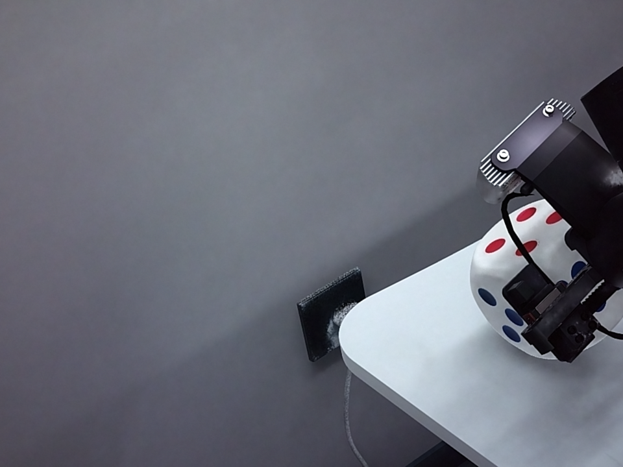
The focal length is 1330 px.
Question: distance from camera to the spot at pixel (277, 277)? Measure in m.
Answer: 1.42 metres

Question: Please compute the straight-line distance between the spot at pixel (13, 226) and the spot at pixel (399, 12). Measure in m.
Answer: 0.45 metres

Question: What's the z-distance of the spot at pixel (5, 405) from the camera? Measure in m.
Answer: 1.28 metres

